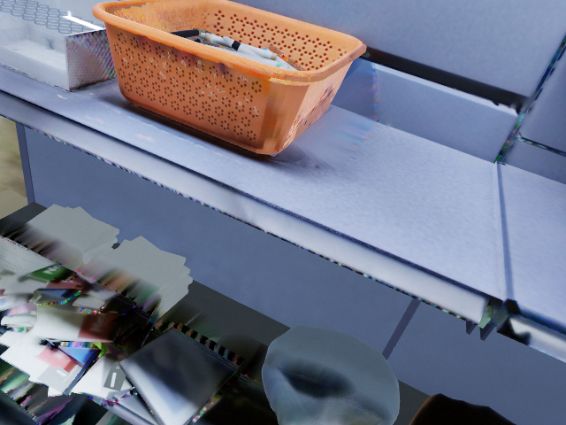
The surface at (471, 421) has a depth from the camera of 63.7 cm.
From the viewpoint of this photo, the grey slab located at (173, 379) is 69.9 cm away.
From the viewpoint of this photo, the surface at (284, 411) is 59.4 cm away.
